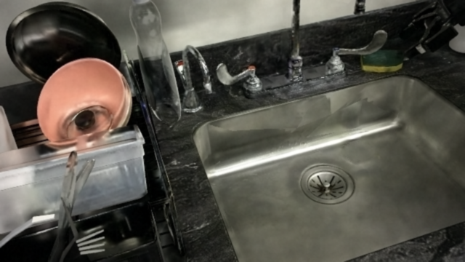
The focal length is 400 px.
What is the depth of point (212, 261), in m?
0.562
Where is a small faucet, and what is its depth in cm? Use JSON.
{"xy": [192, 108], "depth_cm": 84.6}
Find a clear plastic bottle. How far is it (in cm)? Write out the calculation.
Position in the image: (161, 87)
Edge pixels: (140, 3), (170, 124)
Size in the image = sqrt((170 - 140)^2 + (124 - 3)^2) = 125 px
Actual size: about 24.2 cm
Depth = focal length * actual size / size in the image = 400 * 24.2 / 125 = 77.4 cm
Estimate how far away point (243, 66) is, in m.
0.919
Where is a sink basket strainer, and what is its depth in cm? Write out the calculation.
Position in the image: (328, 185)
Edge pixels: (307, 185), (346, 185)
Size in the image = 346 - 307 = 39 px
Actual size: about 8.4 cm
Depth = focal length * actual size / size in the image = 400 * 8.4 / 39 = 86.2 cm
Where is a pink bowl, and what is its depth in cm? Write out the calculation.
Position in the image: (56, 111)
Edge pixels: (37, 106), (126, 87)
Size in the image = sqrt((126 - 37)^2 + (106 - 87)^2) = 91 px
Actual size: about 13.5 cm
Depth = focal length * actual size / size in the image = 400 * 13.5 / 91 = 59.3 cm
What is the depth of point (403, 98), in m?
0.936
